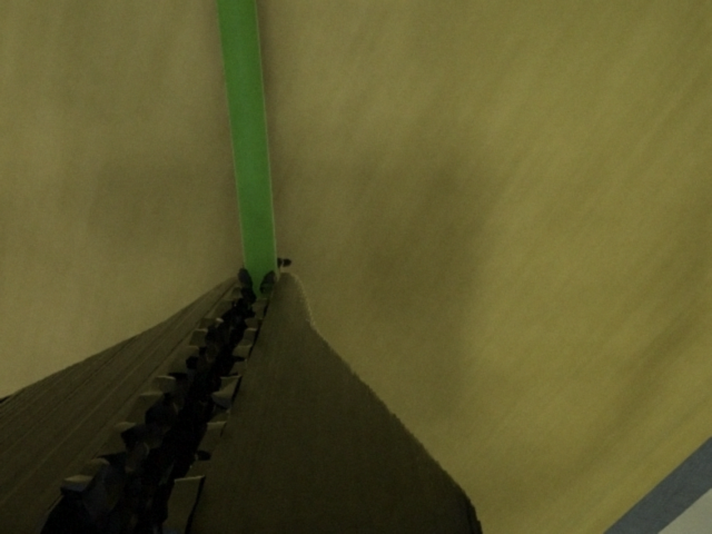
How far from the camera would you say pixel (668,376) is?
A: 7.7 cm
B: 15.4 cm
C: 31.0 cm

B

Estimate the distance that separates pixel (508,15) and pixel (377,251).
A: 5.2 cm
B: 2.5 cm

A

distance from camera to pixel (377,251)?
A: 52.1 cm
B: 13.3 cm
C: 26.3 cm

B

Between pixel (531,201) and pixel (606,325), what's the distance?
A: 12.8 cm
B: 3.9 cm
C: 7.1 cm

B

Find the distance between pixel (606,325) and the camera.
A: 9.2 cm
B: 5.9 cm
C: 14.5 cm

C

